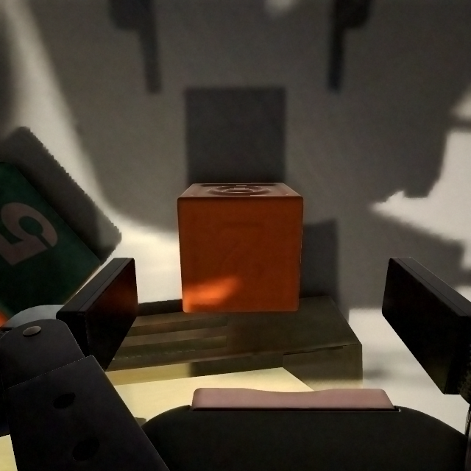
The red-orange block at pixel <262, 226>: how wide?
Approximately 0.053 metres

Give the depth of the red-orange block at pixel <262, 226> relative to the camera.
Approximately 0.137 metres

